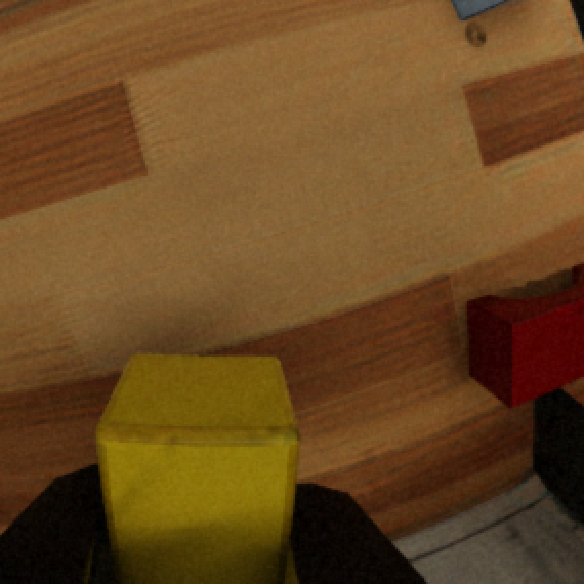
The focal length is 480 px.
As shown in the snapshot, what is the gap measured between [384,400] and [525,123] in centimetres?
10.9

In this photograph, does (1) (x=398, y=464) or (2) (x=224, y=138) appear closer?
(2) (x=224, y=138)

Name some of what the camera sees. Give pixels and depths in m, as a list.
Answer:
- yellow block [205,527]: 0.068 m
- red arch block [519,363]: 0.140 m

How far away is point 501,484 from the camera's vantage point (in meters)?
0.189

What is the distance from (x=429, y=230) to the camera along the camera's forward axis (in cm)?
15.6

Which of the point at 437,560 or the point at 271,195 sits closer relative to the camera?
the point at 271,195

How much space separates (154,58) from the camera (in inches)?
5.13

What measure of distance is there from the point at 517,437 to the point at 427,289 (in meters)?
0.083

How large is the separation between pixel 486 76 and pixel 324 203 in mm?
73

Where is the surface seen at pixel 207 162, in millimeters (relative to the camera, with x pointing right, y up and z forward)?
(-25, 39, 141)

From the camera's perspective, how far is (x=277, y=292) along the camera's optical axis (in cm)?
15.3

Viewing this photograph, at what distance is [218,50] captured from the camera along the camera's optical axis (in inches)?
5.22

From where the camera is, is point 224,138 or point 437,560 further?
point 437,560

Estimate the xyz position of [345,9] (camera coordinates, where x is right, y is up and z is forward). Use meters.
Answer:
(0.020, 0.088, 0.135)

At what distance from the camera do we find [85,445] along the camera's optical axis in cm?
15.8

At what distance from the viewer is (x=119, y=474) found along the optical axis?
0.064 metres

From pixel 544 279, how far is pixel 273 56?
12.7cm

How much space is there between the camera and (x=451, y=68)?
145mm
